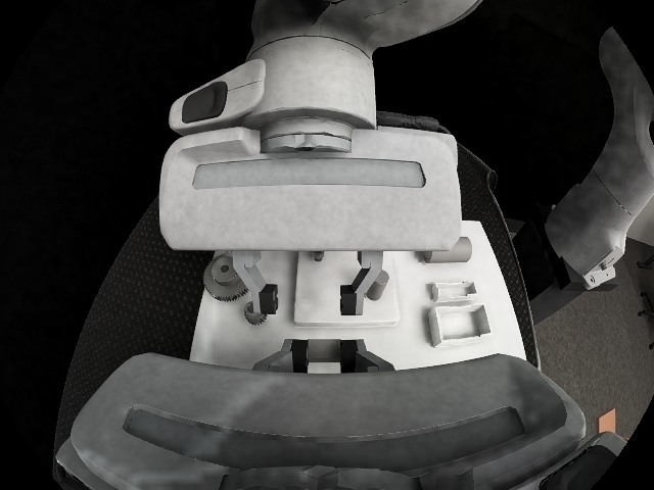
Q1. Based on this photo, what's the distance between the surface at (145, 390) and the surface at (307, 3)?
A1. 21.1 cm

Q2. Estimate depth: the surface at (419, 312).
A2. 25.1 cm

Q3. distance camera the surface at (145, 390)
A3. 6.9 cm

